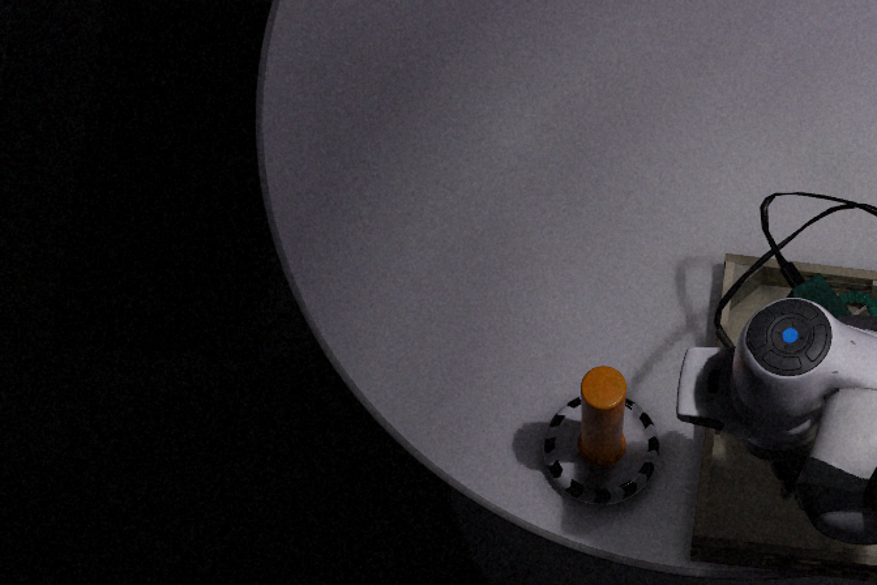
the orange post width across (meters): 0.10
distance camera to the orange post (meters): 4.53
